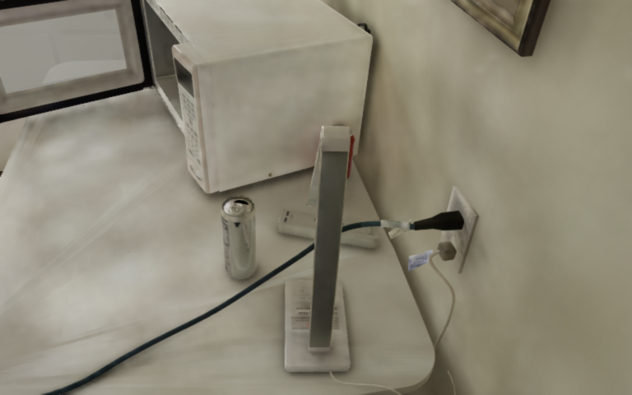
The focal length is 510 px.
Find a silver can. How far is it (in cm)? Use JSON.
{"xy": [240, 206], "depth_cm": 84.8}
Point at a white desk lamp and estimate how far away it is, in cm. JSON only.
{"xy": [319, 329], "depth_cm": 77.0}
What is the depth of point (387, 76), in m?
1.02
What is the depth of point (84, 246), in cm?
96.6
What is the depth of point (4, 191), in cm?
107.3
